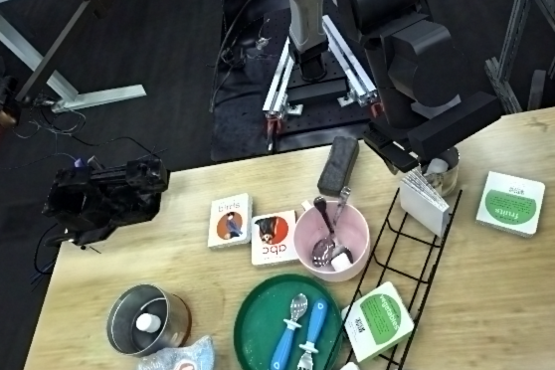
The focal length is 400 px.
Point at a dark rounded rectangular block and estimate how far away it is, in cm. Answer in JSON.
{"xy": [342, 169], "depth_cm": 77.8}
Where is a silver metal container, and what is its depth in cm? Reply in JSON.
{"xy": [130, 300], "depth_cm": 71.0}
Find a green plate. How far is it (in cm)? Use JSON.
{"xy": [254, 358], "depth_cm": 66.1}
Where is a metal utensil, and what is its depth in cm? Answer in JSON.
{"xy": [321, 202], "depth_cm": 68.0}
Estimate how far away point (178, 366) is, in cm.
62.1
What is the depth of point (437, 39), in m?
0.353
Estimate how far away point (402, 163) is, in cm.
46.1
